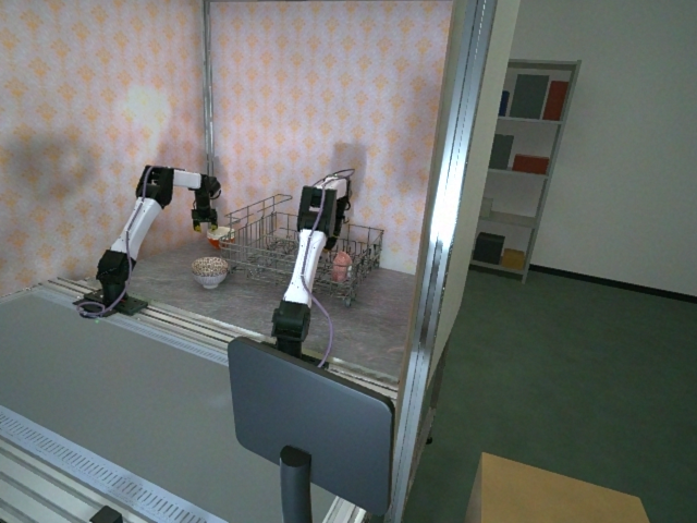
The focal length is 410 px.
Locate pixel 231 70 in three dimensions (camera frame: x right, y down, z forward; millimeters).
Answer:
(-498, -814, 1730)

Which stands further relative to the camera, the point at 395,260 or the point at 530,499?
the point at 395,260

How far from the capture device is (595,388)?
92.74 inches

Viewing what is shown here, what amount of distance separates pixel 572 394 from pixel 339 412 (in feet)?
7.819

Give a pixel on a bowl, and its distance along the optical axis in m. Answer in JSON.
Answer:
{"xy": [203, 263], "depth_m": 1.408}

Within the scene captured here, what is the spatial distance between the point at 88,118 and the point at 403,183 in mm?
1117

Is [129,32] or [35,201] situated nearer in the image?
[35,201]

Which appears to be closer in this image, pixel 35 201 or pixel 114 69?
pixel 35 201

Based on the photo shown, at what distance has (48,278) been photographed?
1.344 meters

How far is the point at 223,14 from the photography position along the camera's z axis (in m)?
1.669

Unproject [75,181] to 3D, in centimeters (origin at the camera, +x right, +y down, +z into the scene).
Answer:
(-91.1, -26.7, 135.8)

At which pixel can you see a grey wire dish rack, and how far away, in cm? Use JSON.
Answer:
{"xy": [295, 246], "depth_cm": 172.6}

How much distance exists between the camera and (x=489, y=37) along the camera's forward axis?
1.548 feet

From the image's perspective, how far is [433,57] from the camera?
1.407m

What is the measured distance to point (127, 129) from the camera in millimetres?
1492

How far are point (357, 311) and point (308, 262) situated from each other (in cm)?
36.0

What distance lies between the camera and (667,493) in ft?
5.589

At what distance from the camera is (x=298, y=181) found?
1.762 meters

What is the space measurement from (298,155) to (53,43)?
0.867 m
